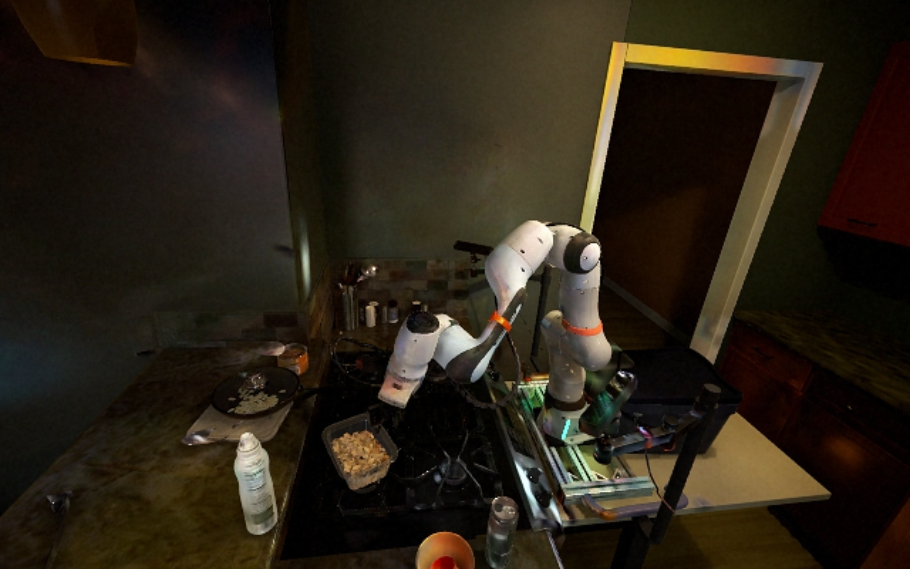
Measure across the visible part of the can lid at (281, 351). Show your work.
True size ≈ 14.2 cm
Edges: (264, 343), (308, 363)
Apparent size = √((308 - 264)² + (363 - 343)²) = 48 px
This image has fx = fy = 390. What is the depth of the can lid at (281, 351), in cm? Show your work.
Distance from the camera = focal length · true size / apparent size = 390 · 14.2 / 48 = 115.4 cm
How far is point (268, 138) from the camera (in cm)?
103.0
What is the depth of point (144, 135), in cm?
98.6
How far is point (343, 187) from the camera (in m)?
1.593
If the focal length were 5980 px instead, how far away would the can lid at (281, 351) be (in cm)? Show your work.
Distance from the camera = focal length · true size / apparent size = 5980 · 14.2 / 48 = 1769.1 cm
